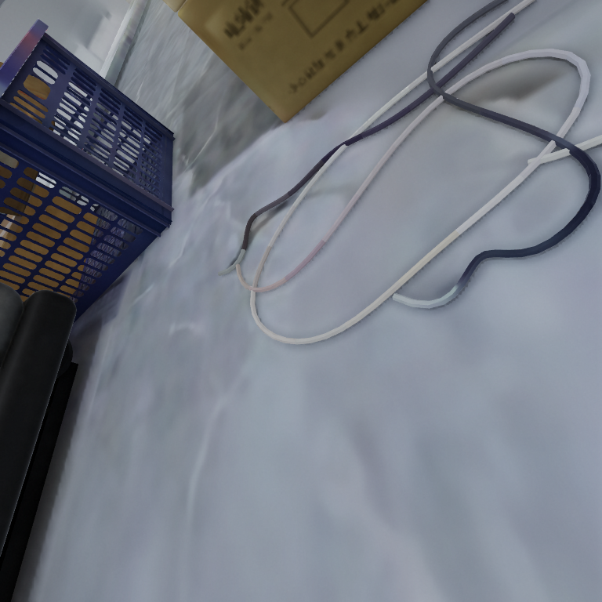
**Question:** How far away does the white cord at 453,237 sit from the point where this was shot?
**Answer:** 28.4 centimeters

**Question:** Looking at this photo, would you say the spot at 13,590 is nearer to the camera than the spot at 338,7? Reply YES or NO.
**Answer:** NO

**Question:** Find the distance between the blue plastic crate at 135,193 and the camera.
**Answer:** 62.9 centimeters

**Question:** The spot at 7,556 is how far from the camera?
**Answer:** 52.5 centimeters

